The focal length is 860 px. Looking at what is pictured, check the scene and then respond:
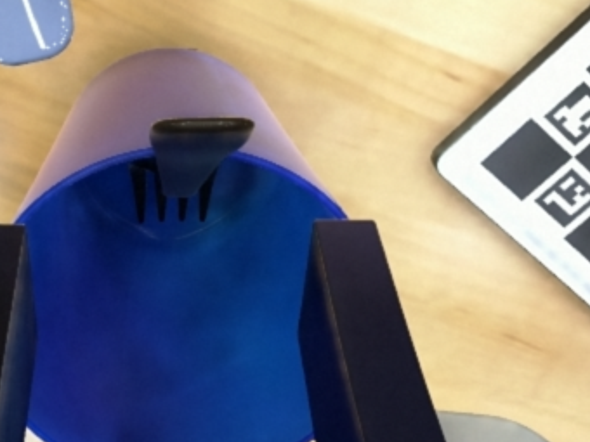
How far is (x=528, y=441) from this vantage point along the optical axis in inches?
3.47

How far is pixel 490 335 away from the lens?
31.5cm

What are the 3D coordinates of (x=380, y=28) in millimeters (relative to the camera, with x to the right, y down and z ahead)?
(25, -56, 254)

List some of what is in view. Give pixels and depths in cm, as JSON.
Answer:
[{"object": "black utensil", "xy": [172, 141], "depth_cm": 11.5}]

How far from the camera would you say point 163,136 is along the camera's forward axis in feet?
0.366

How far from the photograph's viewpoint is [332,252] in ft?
0.332

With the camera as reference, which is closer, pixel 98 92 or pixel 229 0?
pixel 98 92

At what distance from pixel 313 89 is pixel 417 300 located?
0.281 ft

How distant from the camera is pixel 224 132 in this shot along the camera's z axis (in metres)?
0.111

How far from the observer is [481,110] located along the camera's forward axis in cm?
26.9

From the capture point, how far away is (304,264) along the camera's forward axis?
0.741 feet

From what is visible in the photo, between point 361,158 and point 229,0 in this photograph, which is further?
point 361,158

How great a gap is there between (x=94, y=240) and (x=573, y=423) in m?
0.191

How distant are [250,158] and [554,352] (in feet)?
0.639

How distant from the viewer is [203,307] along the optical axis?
0.801 feet

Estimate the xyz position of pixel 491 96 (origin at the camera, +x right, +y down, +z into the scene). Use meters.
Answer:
(0.058, -0.038, 0.269)

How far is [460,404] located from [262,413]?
138mm
